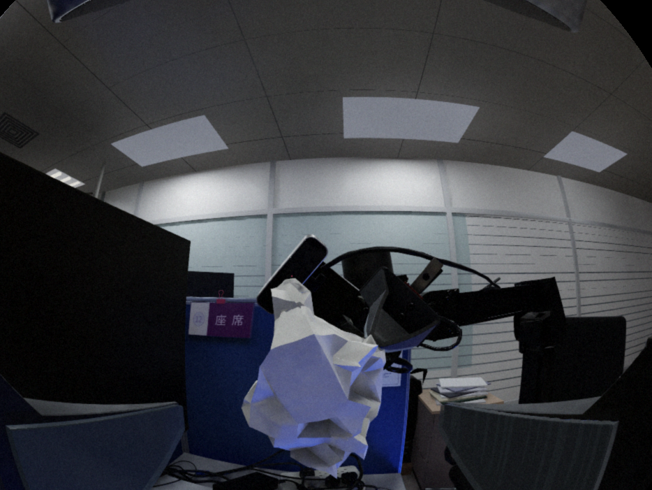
Would the hand remain short of point (x=161, y=241) following a 60 cm forward move along its axis? Yes or no?
no
What distance lies between the white paper ball near (x=315, y=388) and the tips of the gripper?
1.8 cm
In image space from the wrist cam, does the gripper go up or down toward point (x=31, y=279)?
up
Would you say point (x=41, y=279) is left or right of the gripper?
left
Compute the x-y correction (tool frame, no approach) needed to point the gripper at point (x=161, y=241).
22.9 cm left, then 14.1 cm up
